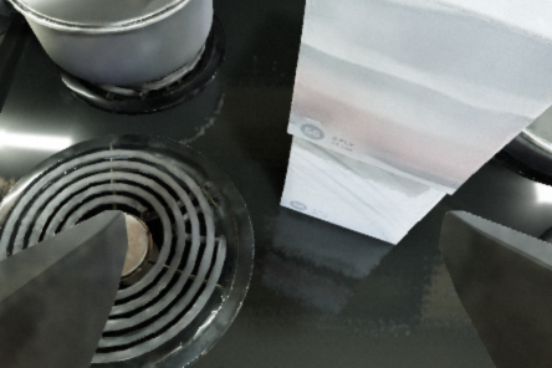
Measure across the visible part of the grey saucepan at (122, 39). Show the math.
Real size: about 16.0 cm
Edge pixels: (49, 56), (212, 20)
Size in the image = sqrt((212 - 49)^2 + (56 - 20)^2) = 167 px
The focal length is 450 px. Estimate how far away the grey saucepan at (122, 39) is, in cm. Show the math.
Depth = focal length * real size / size in the image = 450 * 16.0 / 167 = 43.1 cm
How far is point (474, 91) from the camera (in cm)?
19.4
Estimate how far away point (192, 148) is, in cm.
43.3
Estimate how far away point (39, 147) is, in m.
0.432
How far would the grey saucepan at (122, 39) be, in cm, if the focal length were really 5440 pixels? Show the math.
Depth = focal length * real size / size in the image = 5440 * 16.0 / 167 = 521.2 cm
